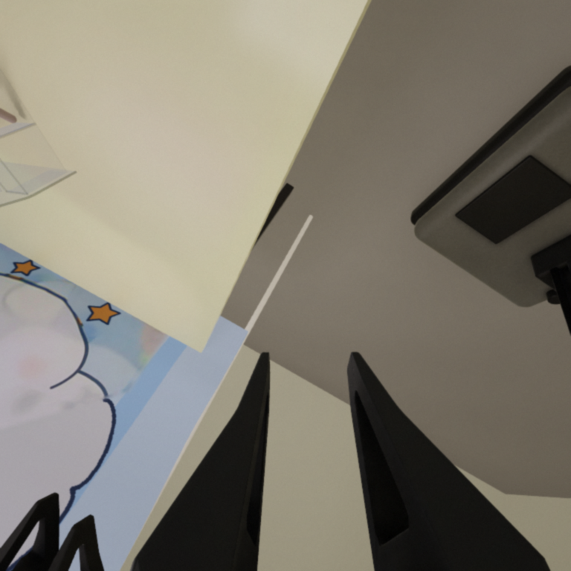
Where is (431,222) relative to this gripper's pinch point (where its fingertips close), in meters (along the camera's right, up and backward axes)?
(0.420, 0.218, -0.719)

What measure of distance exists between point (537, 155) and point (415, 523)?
85.4 cm

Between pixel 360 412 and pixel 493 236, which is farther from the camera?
pixel 493 236

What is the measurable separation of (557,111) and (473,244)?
1.131 ft

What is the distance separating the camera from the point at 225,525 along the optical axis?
0.06 metres

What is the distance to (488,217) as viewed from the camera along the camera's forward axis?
76.3 cm

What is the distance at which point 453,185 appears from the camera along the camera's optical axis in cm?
82.8

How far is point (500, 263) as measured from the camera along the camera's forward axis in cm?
84.9

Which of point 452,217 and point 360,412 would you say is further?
point 452,217

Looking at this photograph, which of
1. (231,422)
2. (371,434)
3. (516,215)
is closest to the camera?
(231,422)

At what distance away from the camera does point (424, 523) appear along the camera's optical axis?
6.3cm

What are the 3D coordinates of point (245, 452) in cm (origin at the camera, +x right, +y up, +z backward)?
(-1.1, -4.4, -7.6)

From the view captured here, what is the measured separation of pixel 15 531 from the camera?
196 mm

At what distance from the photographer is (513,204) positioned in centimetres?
71.9

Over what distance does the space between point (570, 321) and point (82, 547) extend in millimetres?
860

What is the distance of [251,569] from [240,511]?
39mm

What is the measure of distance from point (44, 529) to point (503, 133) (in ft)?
3.41

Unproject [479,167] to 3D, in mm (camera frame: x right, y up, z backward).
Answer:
(497, 303, -737)

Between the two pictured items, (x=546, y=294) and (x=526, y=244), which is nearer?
(x=526, y=244)

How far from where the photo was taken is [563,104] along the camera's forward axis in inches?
22.86

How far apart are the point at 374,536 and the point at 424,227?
2.951 feet

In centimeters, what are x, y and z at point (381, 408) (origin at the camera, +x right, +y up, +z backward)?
(3.0, -3.9, -9.1)

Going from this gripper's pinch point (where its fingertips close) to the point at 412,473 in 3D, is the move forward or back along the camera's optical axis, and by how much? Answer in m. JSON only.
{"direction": "back", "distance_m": 0.056}

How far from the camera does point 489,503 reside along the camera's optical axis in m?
0.06

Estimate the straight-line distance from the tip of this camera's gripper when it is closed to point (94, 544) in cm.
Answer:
22.8

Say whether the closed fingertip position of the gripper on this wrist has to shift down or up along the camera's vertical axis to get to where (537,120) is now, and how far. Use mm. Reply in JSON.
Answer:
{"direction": "up", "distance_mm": 391}

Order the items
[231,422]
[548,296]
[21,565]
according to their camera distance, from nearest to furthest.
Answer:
[231,422] → [21,565] → [548,296]
